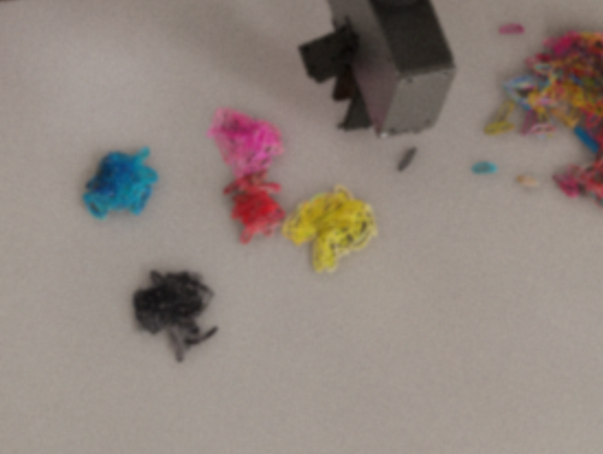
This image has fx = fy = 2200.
Range to the spot at pixel [441, 42], in m? -> 1.53
I'd like the distance from the camera to the spot at pixel [176, 349]. I need it in m. -> 1.65
Guess how far the spot at pixel [435, 71] is from the lens. I need it in m. -> 1.51
How far does the spot at pixel [336, 185] lie from the point of view of this shot, in m? -> 1.69
